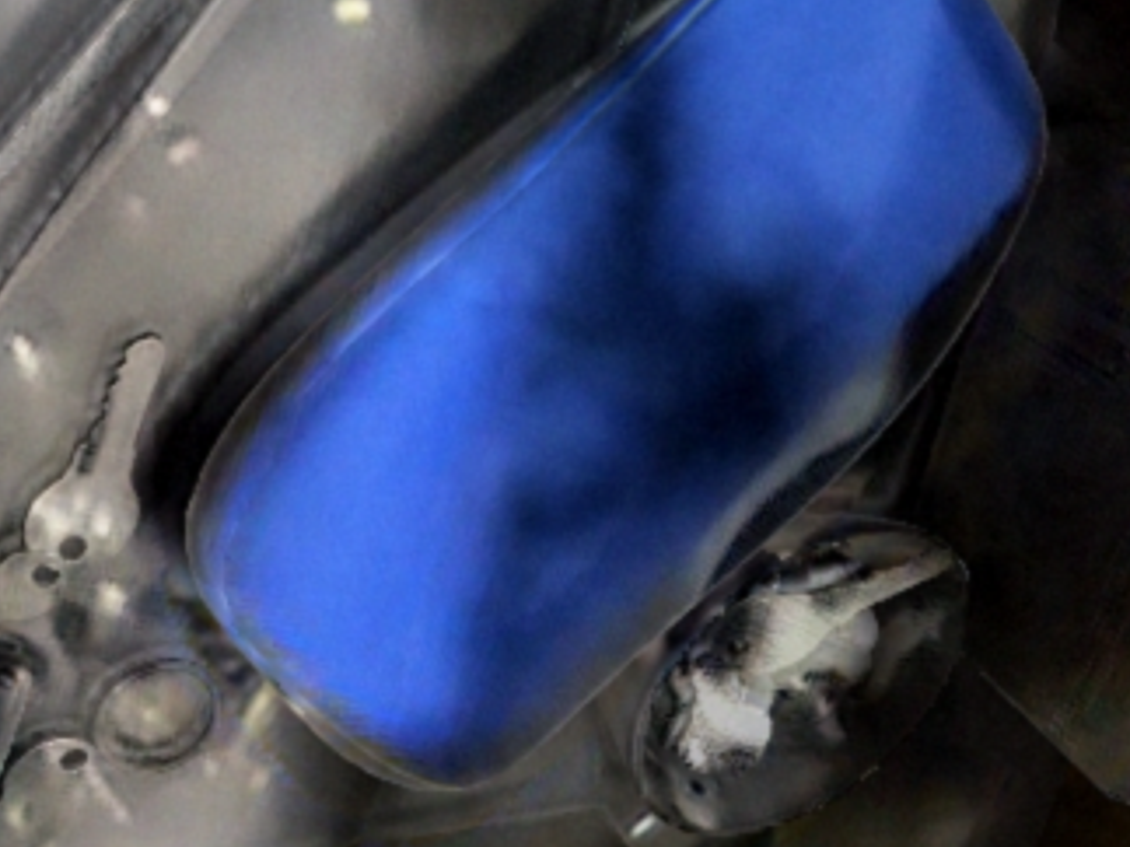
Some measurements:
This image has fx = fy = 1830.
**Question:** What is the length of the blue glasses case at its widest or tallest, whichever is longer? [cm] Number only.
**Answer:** 15.9

